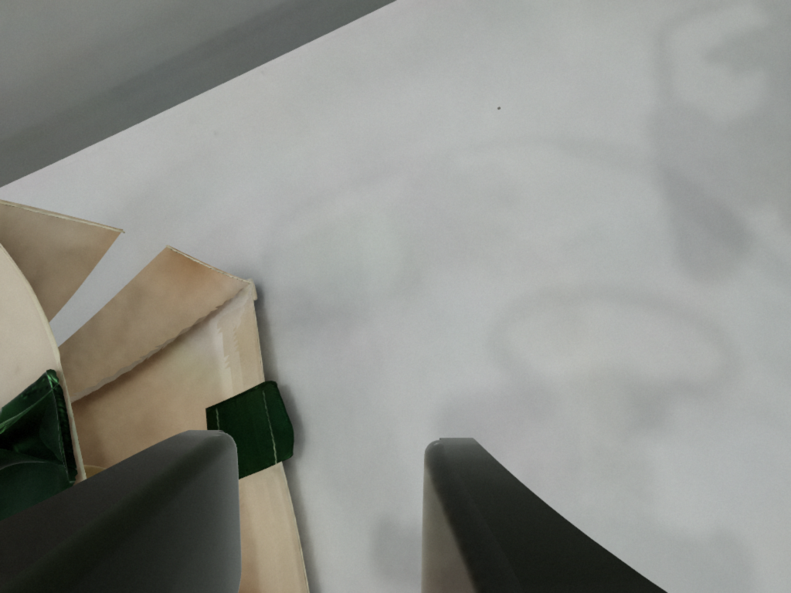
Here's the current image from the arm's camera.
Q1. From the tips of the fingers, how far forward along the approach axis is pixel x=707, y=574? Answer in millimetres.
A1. ~135 millimetres

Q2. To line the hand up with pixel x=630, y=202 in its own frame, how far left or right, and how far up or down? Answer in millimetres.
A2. 124 millimetres to the right / 30 millimetres up

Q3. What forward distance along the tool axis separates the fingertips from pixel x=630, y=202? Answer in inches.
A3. ~8.7 inches

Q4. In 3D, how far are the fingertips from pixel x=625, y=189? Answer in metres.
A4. ~0.258 metres

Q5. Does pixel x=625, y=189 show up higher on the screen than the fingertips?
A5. yes

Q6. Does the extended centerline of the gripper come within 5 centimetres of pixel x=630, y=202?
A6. no

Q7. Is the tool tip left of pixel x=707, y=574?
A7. yes

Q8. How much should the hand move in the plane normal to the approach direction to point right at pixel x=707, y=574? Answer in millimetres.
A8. 131 millimetres to the right / 112 millimetres down

